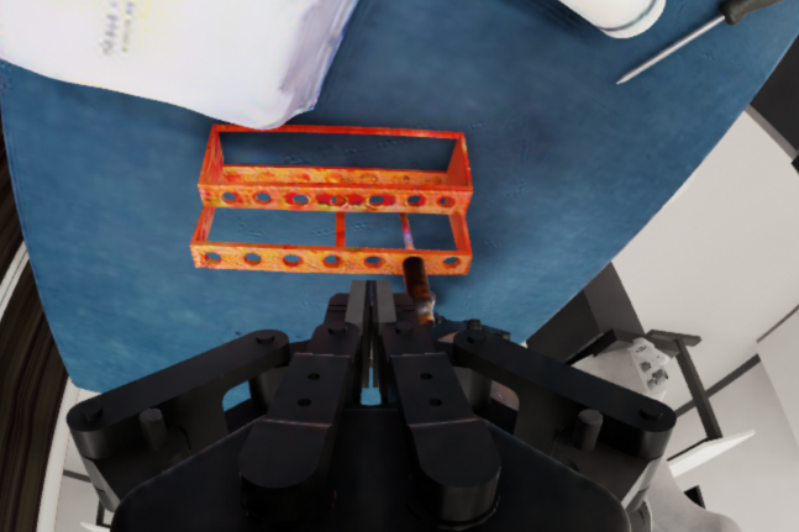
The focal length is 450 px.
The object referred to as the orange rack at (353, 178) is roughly 178 mm long.
